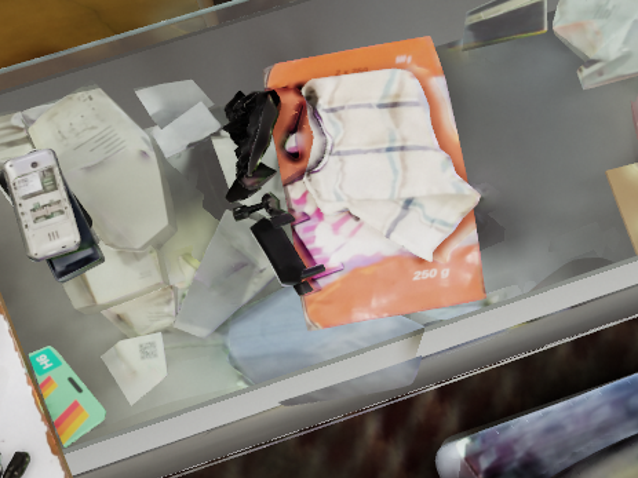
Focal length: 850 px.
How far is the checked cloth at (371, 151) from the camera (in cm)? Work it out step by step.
True span: about 25.6 cm
Opposite edges: (330, 76), (431, 261)
Span in pixels = sqrt((431 - 330)^2 + (261 - 76)^2) = 211 px
Distance from the camera = focal length * true span / span in pixels = 850 * 25.6 / 211 = 103.1 cm
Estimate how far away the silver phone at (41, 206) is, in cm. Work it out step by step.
True span: about 12.6 cm
Opposite edges: (27, 154), (56, 256)
Span in pixels = sqrt((56 - 27)^2 + (256 - 154)^2) = 106 px
Distance from the camera = focal length * true span / span in pixels = 850 * 12.6 / 106 = 101.0 cm
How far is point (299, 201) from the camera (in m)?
1.016
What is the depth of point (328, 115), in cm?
101.4
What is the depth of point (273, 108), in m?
0.988
